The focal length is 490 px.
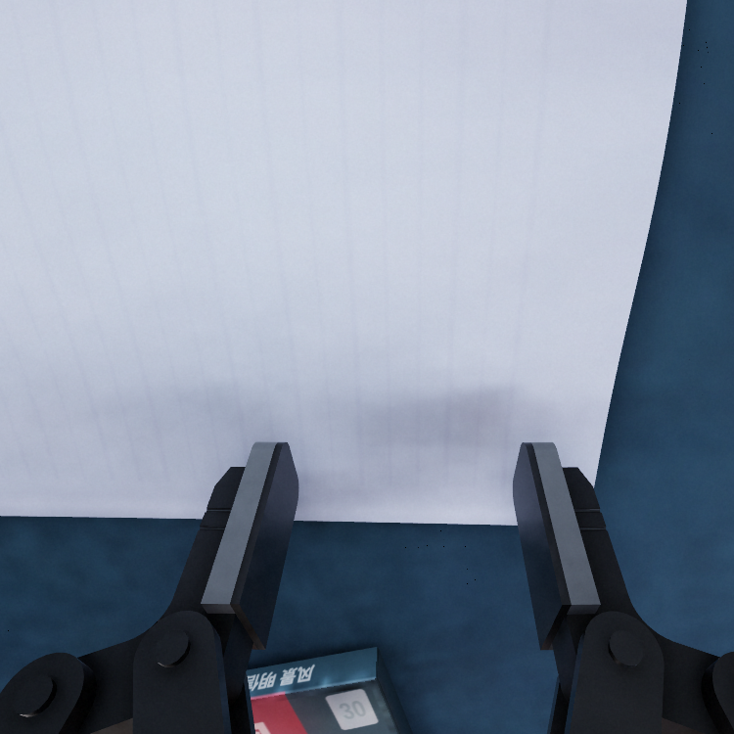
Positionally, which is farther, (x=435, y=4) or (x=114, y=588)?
(x=114, y=588)

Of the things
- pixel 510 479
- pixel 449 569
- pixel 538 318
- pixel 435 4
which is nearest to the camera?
pixel 435 4

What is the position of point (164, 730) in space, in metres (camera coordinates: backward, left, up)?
(-0.074, 0.028, -0.052)

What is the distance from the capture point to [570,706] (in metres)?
0.073

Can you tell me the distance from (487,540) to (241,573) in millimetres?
89

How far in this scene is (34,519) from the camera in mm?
165

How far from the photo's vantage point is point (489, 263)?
0.359 feet

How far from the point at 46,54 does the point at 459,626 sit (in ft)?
0.627

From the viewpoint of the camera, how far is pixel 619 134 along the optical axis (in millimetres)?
94

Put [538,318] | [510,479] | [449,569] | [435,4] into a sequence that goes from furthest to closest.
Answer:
[449,569] > [510,479] > [538,318] > [435,4]

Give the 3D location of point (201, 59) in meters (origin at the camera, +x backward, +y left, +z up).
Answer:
(-0.101, 0.032, 0.061)

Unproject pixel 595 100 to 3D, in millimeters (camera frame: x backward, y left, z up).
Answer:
(-93, -46, 53)

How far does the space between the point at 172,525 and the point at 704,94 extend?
0.602ft

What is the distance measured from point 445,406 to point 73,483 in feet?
0.364

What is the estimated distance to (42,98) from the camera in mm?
108

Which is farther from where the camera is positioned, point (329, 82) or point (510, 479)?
point (510, 479)

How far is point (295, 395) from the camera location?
0.437 ft

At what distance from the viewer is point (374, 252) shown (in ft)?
0.367

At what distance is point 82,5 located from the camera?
0.101 meters

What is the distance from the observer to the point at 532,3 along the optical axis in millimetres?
90

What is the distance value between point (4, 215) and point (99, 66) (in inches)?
1.63

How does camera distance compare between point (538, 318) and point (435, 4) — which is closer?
point (435, 4)

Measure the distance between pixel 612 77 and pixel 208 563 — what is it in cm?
12.2
